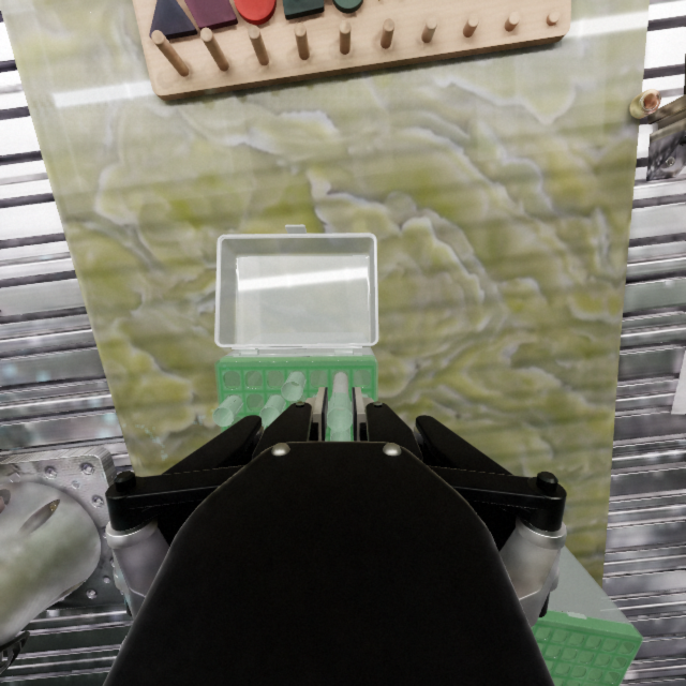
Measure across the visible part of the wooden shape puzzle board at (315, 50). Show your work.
True span ≈ 34.4 cm
Opposite edges: (143, 50), (505, 50)
Span in the image = 505 - 143 = 362 px
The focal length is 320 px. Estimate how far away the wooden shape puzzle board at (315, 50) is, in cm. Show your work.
Depth = focal length · true span / span in the image = 320 · 34.4 / 362 = 30.4 cm
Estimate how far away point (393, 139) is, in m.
0.330
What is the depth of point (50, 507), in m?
0.386
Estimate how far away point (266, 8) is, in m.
0.293
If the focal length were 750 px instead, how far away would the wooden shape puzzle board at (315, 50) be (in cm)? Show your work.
Depth = focal length · true span / span in the image = 750 · 34.4 / 362 = 71.3 cm
